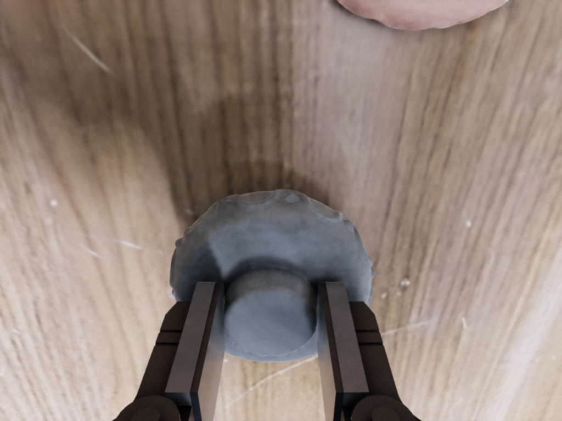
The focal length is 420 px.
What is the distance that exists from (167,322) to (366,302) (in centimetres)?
5.8

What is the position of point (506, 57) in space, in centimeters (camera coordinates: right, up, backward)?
(6.8, 4.6, -12.6)

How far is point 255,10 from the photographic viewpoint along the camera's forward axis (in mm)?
119

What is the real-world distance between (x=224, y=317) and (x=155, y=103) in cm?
7.0

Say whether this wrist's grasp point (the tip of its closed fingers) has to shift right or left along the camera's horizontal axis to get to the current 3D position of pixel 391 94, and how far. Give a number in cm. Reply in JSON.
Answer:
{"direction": "right", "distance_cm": 3.8}

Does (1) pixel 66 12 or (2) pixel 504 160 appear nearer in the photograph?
(1) pixel 66 12

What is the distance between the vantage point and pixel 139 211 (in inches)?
5.98

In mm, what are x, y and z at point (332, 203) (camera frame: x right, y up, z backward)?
(18, 3, -150)

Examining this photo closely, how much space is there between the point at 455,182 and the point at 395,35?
55 mm

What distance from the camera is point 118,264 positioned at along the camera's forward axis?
0.537ft

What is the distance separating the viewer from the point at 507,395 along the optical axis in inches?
8.06

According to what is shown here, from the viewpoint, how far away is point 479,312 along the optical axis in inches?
6.98

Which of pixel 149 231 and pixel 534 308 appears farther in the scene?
pixel 534 308

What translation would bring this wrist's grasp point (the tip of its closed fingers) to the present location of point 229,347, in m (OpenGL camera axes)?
(-0.013, -0.012, -0.016)

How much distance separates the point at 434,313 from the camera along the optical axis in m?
0.177

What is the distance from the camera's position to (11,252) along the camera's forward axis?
161 millimetres

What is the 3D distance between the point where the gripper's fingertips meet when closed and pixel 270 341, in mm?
6

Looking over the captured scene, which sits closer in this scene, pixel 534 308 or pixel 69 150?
pixel 69 150

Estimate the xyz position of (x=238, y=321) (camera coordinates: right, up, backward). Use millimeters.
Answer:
(-11, -30, -113)

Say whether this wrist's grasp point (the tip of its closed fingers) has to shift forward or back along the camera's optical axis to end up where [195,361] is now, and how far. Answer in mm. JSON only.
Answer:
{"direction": "back", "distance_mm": 25}

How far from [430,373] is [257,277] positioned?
0.129 meters

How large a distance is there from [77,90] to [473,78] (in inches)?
4.82

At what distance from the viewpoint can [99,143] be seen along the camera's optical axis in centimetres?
13.9

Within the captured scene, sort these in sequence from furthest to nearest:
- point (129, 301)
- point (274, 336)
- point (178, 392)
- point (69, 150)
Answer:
point (129, 301) > point (69, 150) > point (274, 336) > point (178, 392)

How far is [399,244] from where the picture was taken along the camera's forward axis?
16.0 cm

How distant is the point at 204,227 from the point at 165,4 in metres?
0.064

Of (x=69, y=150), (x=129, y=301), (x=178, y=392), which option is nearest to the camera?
(x=178, y=392)
